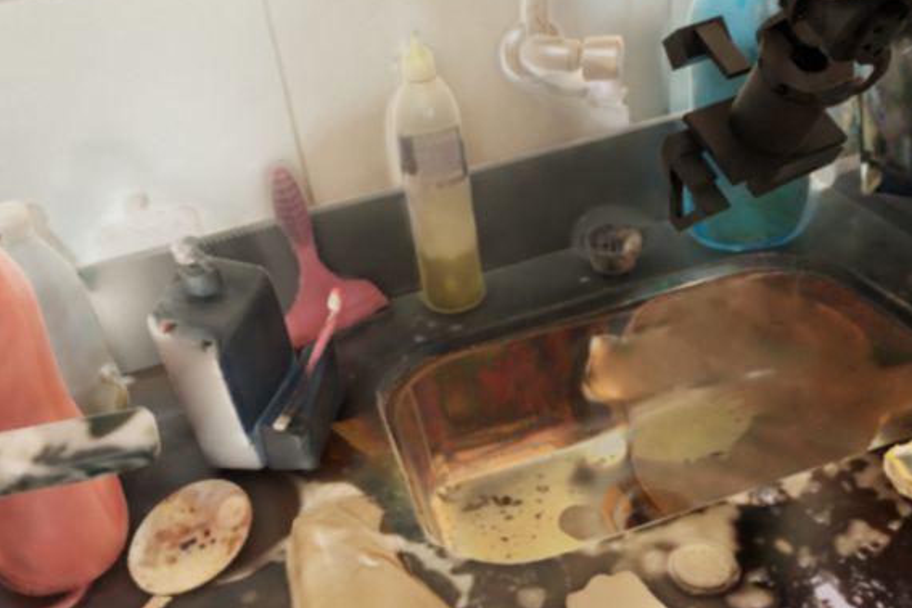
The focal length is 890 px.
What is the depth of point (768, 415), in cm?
92.2
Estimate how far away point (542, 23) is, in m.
0.807
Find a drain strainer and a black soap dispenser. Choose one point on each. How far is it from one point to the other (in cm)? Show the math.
Drain strainer: at (610, 238), depth ≈ 87.7 cm
Black soap dispenser: at (246, 343), depth ≈ 68.4 cm
Offset in the image plane ≈ 33.7 cm
Depth offset = 87.7 − 68.4 = 19.3 cm
Total distance = √(offset in the image plane² + depth offset²) = √(33.7² + 19.3²) = 38.8 cm
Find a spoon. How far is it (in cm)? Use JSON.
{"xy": [217, 525], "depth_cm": 66.2}
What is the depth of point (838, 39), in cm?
52.1
